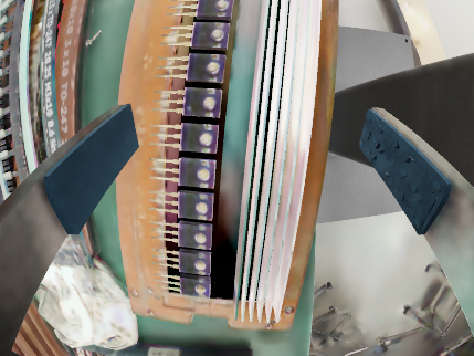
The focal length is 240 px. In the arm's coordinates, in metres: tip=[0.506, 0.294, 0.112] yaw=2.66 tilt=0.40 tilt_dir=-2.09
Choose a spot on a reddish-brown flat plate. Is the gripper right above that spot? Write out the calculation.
Reddish-brown flat plate: pixel (81, 19)
Going straight down, the gripper lands at: (247, 124)
Offset right in the picture ≈ -0.134 m
Offset up in the picture ≈ 0.092 m
Picture right, in the arm's axes = (cos(yaw), sin(yaw)) = (cos(2.66), sin(2.66)) = (-0.886, 0.463)
Picture up, in the arm's axes = (-sin(yaw), cos(yaw)) = (-0.463, -0.886)
Move = offset right * picture right + offset up * picture up = -0.134 * (-0.886, 0.463) + 0.092 * (-0.463, -0.886) = (0.076, -0.144) m
Target = tip + move = (0.506, 0.294) + (0.076, -0.144) = (0.582, 0.150) m
Length of the move = sqrt(0.076^2 + (-0.144)^2) = 0.163 m
Lined up (within 0.02 m)? 0.163 >= 0.02, so no
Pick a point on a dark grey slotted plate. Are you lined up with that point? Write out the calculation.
Dark grey slotted plate: pixel (48, 118)
Going straight down, the gripper lands at: (247, 124)
Offset right in the picture ≈ -0.159 m
Offset up in the picture ≈ 0.012 m
Picture right, in the arm's axes = (cos(yaw), sin(yaw)) = (cos(2.66), sin(2.66)) = (-0.886, 0.463)
Picture up, in the arm's axes = (-sin(yaw), cos(yaw)) = (-0.463, -0.886)
Move = offset right * picture right + offset up * picture up = -0.159 * (-0.886, 0.463) + 0.012 * (-0.463, -0.886) = (0.135, -0.084) m
Target = tip + move = (0.506, 0.294) + (0.135, -0.084) = (0.641, 0.210) m
Length of the move = sqrt(0.135^2 + (-0.084)^2) = 0.159 m
Lined up (within 0.02 m)? 0.159 >= 0.02, so no
